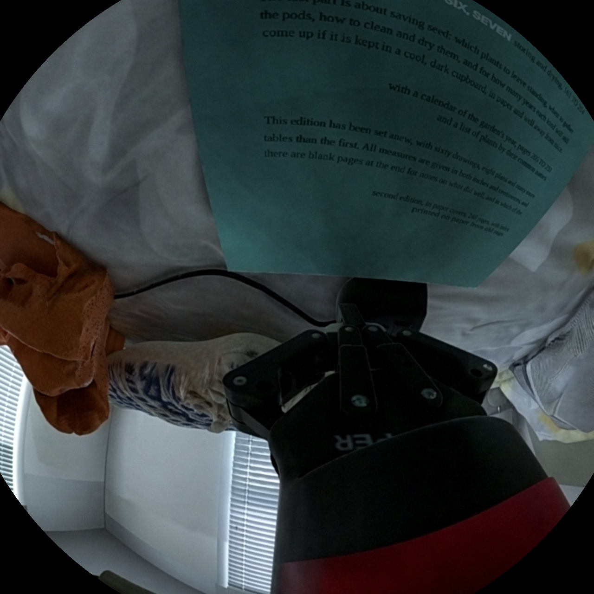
Q: When you look at this photo, can you tell me which of the two, pixel [197, 375] or the orange blanket at [69, 316], is positioned farther away from the camera that took it?
A: pixel [197, 375]
Q: Find the distance between pixel [220, 301] and the camera. Answer in centimetres.
A: approx. 23.3 centimeters
Q: Along the viewing direction, how far away is pixel [230, 281], in centimetres?
A: approx. 20.1 centimeters
Q: How far off is pixel [290, 384] from whoever took this picture, in centimetres?
A: approx. 10.5 centimeters
Q: So how far is pixel [481, 184] from the orange blanket at [69, 316], in centimetres?
A: approx. 25.7 centimeters
Q: In terms of distance to the camera, which is greater: pixel [284, 318] or pixel [137, 326]?
A: pixel [137, 326]
